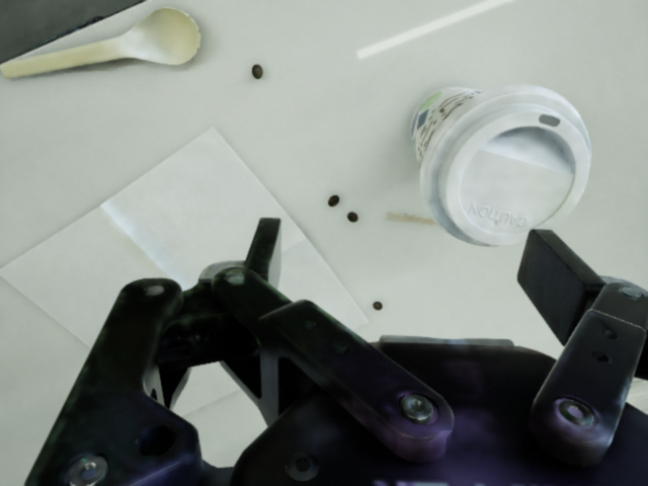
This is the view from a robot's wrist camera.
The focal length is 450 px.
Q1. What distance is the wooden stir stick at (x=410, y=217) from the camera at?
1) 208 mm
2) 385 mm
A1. 2) 385 mm

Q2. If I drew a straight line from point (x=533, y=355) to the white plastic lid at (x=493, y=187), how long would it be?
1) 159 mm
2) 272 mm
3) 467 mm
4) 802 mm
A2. 1) 159 mm

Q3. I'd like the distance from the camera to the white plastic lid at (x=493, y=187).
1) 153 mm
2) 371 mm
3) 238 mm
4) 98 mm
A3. 3) 238 mm

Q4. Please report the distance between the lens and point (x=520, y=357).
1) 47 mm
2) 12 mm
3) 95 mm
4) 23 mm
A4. 3) 95 mm

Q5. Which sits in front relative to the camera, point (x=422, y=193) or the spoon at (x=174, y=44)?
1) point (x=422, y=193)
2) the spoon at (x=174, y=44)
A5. 1) point (x=422, y=193)

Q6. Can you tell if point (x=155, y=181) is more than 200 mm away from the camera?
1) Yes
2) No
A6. 1) Yes

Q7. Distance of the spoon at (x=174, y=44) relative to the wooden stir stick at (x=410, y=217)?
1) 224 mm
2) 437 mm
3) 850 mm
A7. 1) 224 mm

